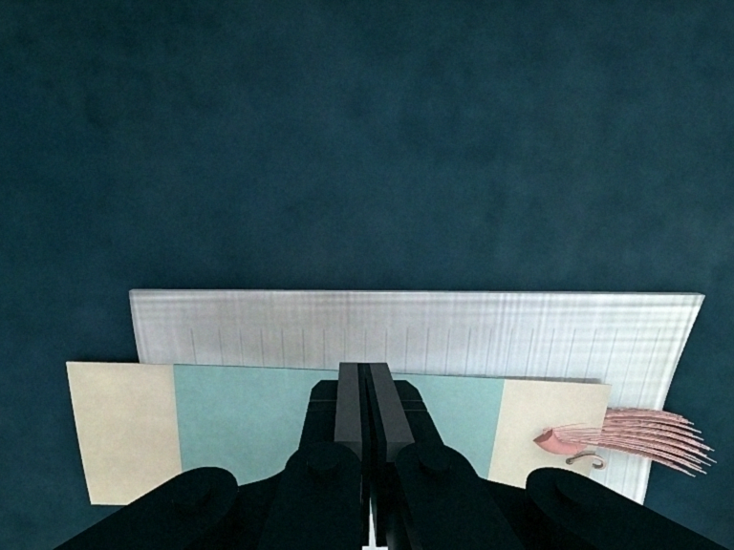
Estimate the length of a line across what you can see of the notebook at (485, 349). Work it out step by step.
Physical size ≈ 21.2 cm
Endpoints: (136, 346), (682, 351)
Size in pixels = √((682 − 136)² + (351 − 346)²) = 546 px
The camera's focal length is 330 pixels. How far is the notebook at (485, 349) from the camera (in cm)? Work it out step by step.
Depth = focal length × physical size / size in pixels = 330 × 21.2 / 546 = 12.8 cm
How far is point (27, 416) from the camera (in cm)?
14.1
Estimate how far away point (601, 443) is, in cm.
13.4
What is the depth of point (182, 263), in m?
0.121
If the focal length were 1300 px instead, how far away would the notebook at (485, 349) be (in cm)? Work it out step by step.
Depth = focal length × physical size / size in pixels = 1300 × 21.2 / 546 = 50.5 cm
